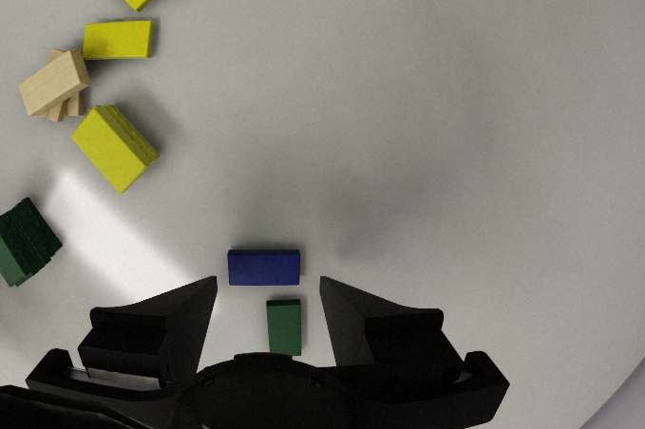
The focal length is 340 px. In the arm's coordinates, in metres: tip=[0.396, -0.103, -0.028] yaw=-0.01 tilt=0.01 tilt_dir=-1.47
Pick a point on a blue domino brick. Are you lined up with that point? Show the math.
Blue domino brick: pixel (272, 269)
Going straight down, the gripper lands at: (268, 273)
Error right in the image ≈ 0.002 m
Error up in the image ≈ 0.004 m
Image right, in the arm's axes = (cos(yaw), sin(yaw)) = (cos(-0.01), sin(-0.01)) = (1.000, -0.010)
Image up, in the arm's axes = (-sin(yaw), cos(yaw)) = (0.010, 1.000)
Move = error right × image right + error up × image up = 0.002 × (1.000, -0.010) + 0.004 × (0.010, 1.000) = (0.002, 0.004) m
New position = tip + move = (0.396, -0.103) + (0.002, 0.004) = (0.398, -0.099) m
Length of the move = √(0.002² + 0.004²) = 0.004 m
Lined up (within 0.02 m)? 0.004 < 0.02, so yes
